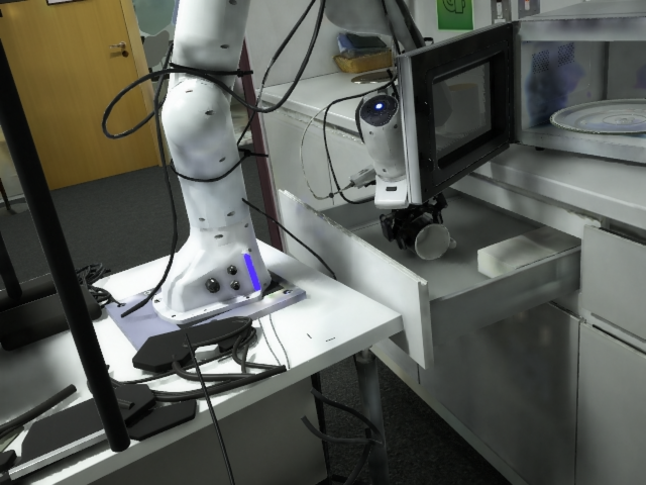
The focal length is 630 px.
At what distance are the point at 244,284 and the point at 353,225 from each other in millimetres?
476

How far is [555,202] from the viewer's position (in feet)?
3.719

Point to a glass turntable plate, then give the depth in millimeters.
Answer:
(606, 117), 1222 millimeters

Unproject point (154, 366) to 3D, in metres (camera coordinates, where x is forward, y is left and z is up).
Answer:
(0.951, 0.255, -0.188)

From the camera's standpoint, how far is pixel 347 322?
1033mm

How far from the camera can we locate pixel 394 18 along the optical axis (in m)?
1.085

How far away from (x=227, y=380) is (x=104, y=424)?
0.602ft

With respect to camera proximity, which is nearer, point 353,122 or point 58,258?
point 58,258

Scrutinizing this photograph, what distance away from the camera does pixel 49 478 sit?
0.780 metres

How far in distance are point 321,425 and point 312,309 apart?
0.393 meters

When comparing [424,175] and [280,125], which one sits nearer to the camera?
[424,175]

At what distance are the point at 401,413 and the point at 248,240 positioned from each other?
105.1 centimetres

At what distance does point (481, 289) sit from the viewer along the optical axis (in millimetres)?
1050

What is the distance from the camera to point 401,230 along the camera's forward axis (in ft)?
4.236

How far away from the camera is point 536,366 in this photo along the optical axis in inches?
50.82

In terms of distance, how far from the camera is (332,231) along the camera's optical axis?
1.216m

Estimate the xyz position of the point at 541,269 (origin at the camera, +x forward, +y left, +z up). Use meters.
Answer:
(1.095, -0.382, -0.047)

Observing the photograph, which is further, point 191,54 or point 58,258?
point 191,54
